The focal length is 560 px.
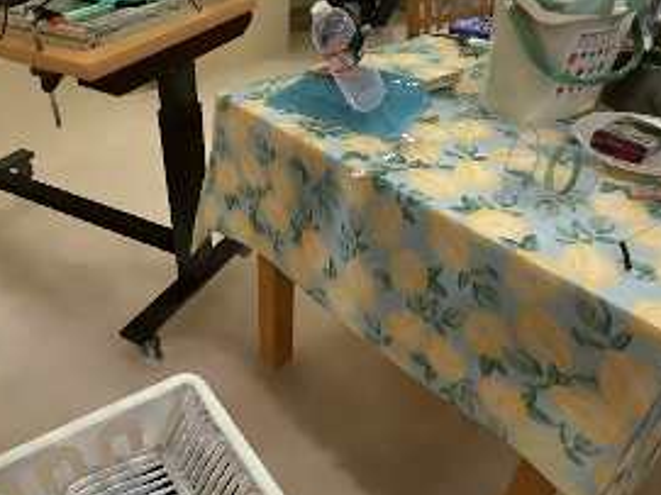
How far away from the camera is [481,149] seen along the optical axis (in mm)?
989

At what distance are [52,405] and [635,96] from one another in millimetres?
1472

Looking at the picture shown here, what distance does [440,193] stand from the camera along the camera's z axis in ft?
2.812

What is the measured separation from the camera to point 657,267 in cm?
74.0

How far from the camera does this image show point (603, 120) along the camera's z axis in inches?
41.83

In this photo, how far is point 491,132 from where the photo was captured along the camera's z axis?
1.048 meters

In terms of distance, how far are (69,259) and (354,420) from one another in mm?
1145

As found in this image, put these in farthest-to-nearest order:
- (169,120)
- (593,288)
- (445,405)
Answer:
(445,405) → (169,120) → (593,288)

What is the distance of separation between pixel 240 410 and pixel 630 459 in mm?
940

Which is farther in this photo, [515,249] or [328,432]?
[328,432]

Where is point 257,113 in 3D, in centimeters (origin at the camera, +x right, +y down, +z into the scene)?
(-14.0, -24.8, 106.8)

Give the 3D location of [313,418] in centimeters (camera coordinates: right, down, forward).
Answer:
(-4.6, 44.0, 142.0)

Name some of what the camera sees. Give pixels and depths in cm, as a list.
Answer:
- white bin [581, 1]: 93.0 cm
- clear plastic bottle [357, 76]: 93.0 cm

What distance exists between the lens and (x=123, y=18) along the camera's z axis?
113.6 centimetres

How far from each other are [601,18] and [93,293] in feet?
4.964

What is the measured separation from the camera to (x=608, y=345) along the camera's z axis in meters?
0.693

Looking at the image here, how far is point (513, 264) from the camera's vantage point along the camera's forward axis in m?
0.755

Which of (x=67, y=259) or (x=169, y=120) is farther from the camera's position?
(x=67, y=259)
